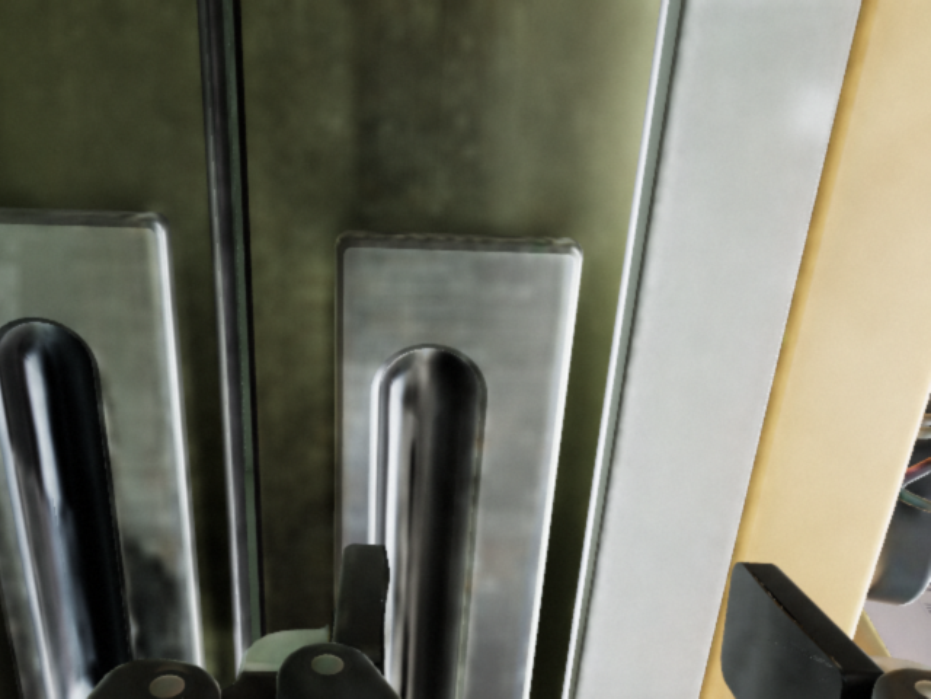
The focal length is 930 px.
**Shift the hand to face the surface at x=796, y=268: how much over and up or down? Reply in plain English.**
For the TCP to aim directly at the surface at x=796, y=268, the required in-plane correction is 6.2 centimeters to the right and 5.1 centimeters up.

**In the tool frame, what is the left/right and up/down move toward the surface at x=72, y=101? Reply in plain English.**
The sideways and vertical offset from the gripper's axis to the surface at x=72, y=101 is 9.5 centimeters to the left and 8.6 centimeters up.

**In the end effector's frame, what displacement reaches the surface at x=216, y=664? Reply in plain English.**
Using the gripper's own axes, the move from the fingertips to the surface at x=216, y=664 is 7.6 centimeters to the left, 6.3 centimeters down and 8.3 centimeters forward.

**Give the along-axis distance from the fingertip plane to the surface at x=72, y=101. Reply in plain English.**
Moving straight along its axis, the tool tip reaches the level of the surface at x=72, y=101 after 4.7 centimeters.

